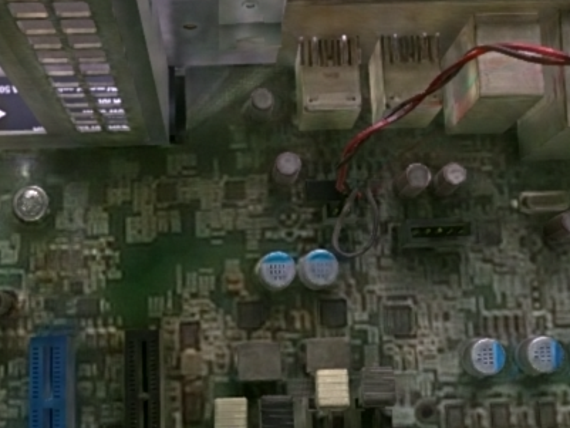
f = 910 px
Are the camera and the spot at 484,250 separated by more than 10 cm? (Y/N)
Y

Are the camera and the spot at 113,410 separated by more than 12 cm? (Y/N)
Y

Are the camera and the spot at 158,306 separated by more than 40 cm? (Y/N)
N

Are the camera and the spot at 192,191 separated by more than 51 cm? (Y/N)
N

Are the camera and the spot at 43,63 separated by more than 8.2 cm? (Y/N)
Y

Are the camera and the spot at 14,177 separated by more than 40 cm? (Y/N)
N

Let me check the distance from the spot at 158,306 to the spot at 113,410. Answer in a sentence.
My estimate is 2.5 cm.

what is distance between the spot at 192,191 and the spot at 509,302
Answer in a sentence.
I get 7.7 cm.

